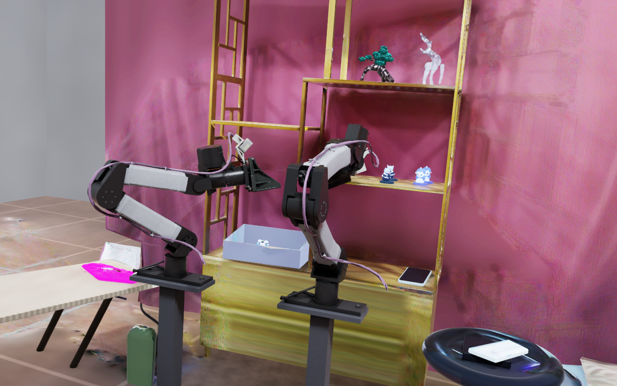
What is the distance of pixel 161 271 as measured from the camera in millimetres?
1609

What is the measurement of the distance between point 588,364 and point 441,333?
400 millimetres

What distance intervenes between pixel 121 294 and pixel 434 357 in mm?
902

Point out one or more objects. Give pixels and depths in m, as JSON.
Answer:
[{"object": "deer figurine", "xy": [434, 56], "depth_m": 1.624}, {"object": "flat white box", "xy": [499, 354], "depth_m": 1.386}, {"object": "teal figurine", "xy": [382, 55], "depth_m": 1.659}, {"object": "black phone", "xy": [411, 278], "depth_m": 1.728}]

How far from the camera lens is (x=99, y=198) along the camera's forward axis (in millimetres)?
1389

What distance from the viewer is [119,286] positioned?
5.324 ft

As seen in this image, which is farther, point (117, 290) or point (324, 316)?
point (117, 290)

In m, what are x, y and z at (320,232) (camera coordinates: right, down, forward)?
(0.028, 0.094, 1.294)

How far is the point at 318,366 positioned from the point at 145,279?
1.799 feet

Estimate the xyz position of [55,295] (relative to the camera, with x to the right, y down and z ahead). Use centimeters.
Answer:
(-70.3, 28.4, 151.9)

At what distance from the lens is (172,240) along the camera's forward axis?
1509 mm

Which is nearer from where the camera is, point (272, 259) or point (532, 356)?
point (532, 356)

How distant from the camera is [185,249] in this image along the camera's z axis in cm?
155.4

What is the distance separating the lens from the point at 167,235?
1.530m

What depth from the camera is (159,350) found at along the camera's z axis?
1.602m

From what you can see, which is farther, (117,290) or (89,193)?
(117,290)

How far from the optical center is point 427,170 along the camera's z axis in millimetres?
1776
